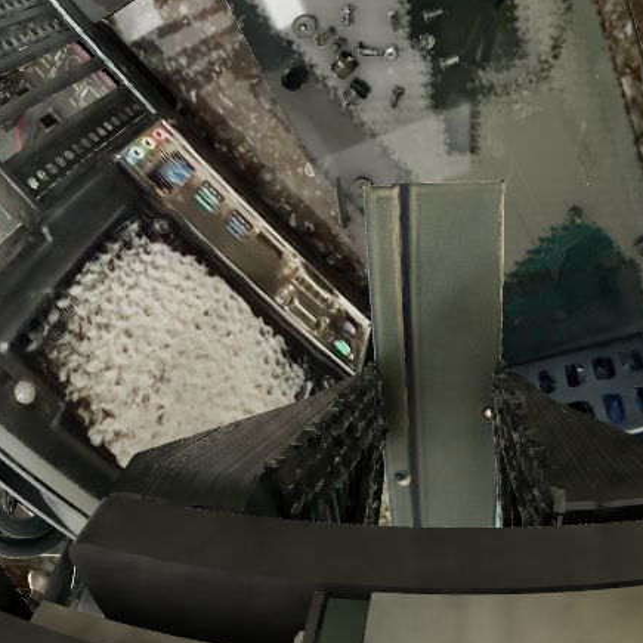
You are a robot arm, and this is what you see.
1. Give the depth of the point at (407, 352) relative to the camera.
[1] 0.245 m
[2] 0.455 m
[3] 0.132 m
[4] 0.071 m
3
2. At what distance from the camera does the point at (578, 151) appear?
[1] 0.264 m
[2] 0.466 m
1
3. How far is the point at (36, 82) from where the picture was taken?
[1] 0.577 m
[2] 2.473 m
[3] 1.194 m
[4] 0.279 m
4
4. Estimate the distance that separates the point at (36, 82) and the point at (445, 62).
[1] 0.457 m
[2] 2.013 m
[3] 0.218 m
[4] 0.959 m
3
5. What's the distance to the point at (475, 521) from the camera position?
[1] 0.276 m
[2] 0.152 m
2
